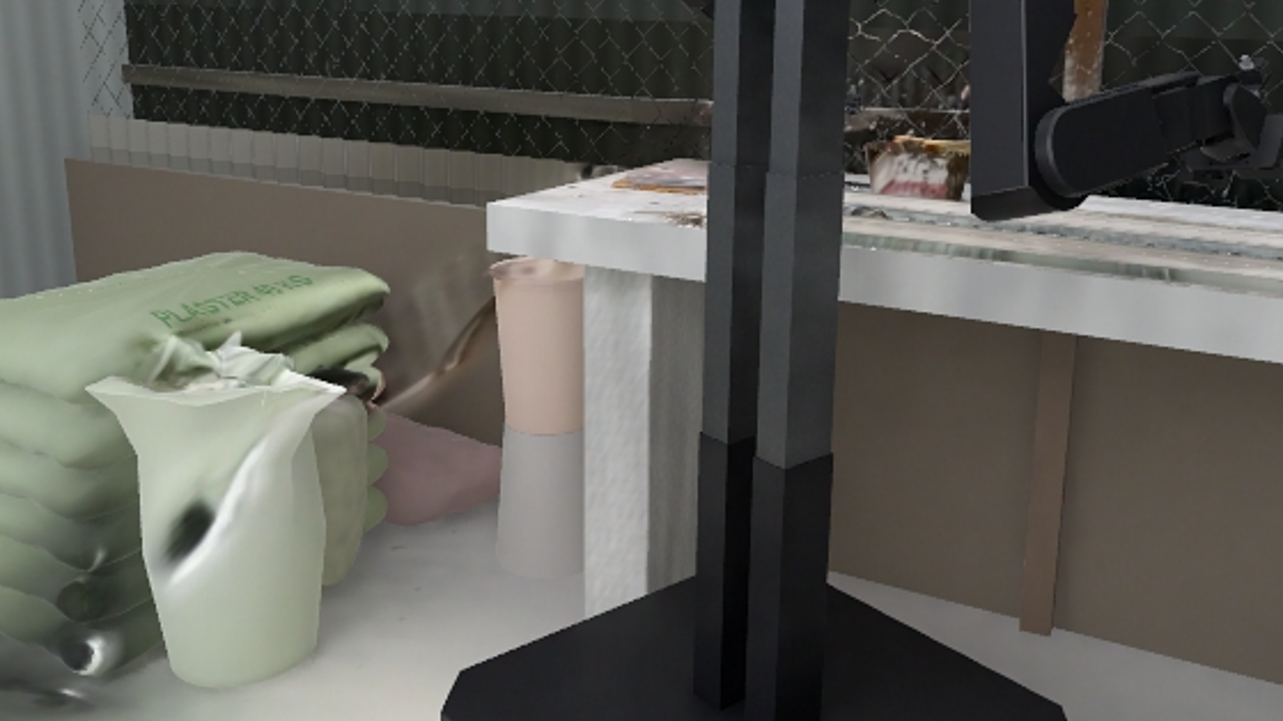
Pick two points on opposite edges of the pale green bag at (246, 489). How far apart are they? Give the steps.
Actual span: about 54.8 cm
Opposite edges: (204, 351), (300, 663)
Span in the image = sqrt((300 - 204)^2 + (663 - 351)^2) = 326 px
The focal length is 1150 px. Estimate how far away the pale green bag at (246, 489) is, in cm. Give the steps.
Distance = focal length * actual span / span in the image = 1150 * 54.8 / 326 = 193.3 cm
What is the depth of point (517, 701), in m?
1.423
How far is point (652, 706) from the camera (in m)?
1.420
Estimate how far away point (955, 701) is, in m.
1.443
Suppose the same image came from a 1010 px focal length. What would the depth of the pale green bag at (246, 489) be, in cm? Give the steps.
Distance = focal length * actual span / span in the image = 1010 * 54.8 / 326 = 169.8 cm
